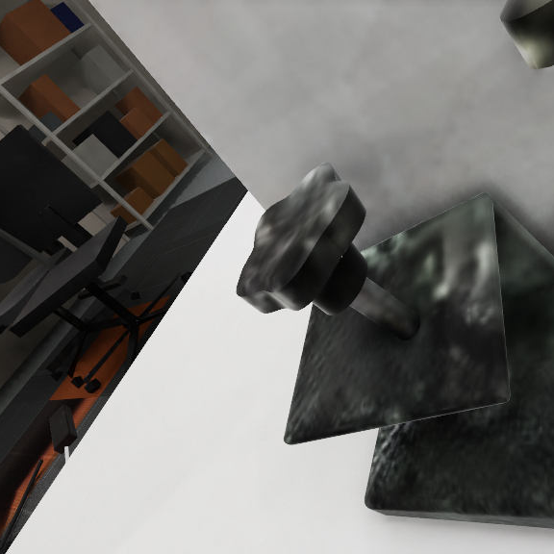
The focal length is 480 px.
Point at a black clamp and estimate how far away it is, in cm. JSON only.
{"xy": [453, 343], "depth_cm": 14.6}
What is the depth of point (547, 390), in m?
0.17
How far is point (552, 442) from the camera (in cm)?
15.6
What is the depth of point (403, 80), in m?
0.16
